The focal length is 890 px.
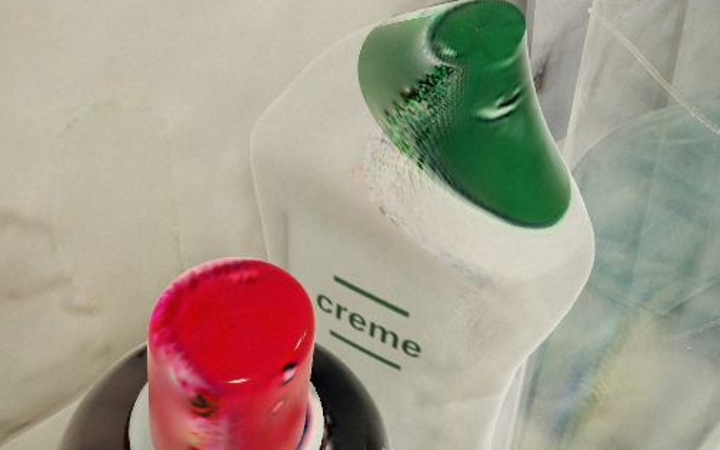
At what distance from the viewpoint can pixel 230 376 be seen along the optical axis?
136 mm

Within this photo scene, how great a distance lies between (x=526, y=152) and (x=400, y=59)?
0.110 feet

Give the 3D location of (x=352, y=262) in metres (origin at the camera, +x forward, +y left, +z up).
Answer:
(0.218, 0.002, -0.009)

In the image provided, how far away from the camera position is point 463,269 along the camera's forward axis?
0.638 feet

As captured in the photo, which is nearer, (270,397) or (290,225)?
(270,397)

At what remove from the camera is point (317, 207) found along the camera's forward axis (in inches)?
8.33

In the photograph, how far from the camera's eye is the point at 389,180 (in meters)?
0.19

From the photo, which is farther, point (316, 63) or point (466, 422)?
point (466, 422)

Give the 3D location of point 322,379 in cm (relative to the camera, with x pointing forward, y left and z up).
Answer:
(17.8, 0.8, -3.1)

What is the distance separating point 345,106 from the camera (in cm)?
18.9

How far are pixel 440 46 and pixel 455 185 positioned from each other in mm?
29

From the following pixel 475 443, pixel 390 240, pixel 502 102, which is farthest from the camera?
pixel 475 443

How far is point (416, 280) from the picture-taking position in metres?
0.21

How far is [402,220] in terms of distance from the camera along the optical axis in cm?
19.1

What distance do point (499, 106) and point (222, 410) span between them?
0.08m

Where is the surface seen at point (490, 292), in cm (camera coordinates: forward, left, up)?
(19.9, -2.9, -1.5)

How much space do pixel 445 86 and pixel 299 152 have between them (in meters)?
0.04

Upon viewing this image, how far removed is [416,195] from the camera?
0.19 m

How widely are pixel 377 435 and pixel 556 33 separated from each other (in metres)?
0.20

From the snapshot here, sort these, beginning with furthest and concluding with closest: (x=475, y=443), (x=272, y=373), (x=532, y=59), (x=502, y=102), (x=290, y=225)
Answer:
(x=532, y=59) > (x=475, y=443) > (x=290, y=225) > (x=502, y=102) > (x=272, y=373)

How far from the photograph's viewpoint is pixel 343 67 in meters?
0.19

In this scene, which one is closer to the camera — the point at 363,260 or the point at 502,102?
the point at 502,102
